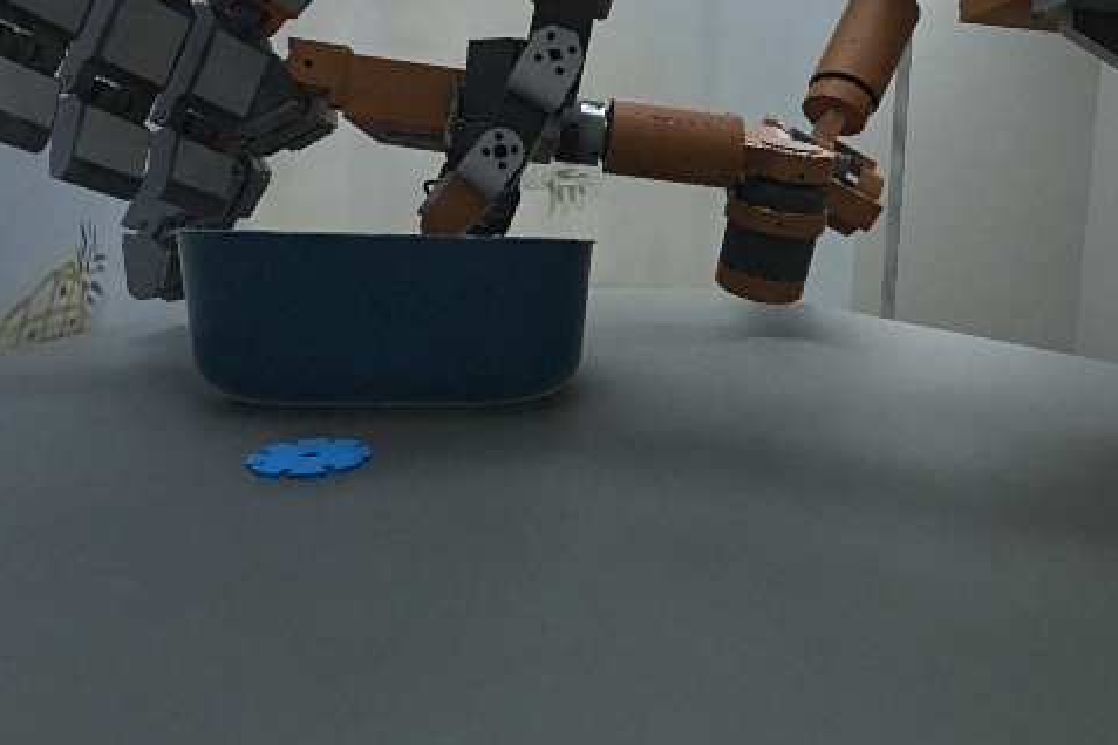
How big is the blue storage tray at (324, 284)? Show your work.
True span ≈ 14.1 cm
Edge pixels: (187, 315), (585, 325)
Span in the image = √((585 − 187)² + (325 − 315)²) = 398 px
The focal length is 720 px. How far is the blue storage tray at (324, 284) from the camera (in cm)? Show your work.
Depth = focal length × true span ÷ span in the image = 720 × 14.1 ÷ 398 = 25.5 cm
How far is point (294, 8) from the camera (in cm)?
34.7
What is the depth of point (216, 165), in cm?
34.4
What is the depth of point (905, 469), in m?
0.21
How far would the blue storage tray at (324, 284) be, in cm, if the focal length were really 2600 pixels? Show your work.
Depth = focal length × true span ÷ span in the image = 2600 × 14.1 ÷ 398 = 92.1 cm
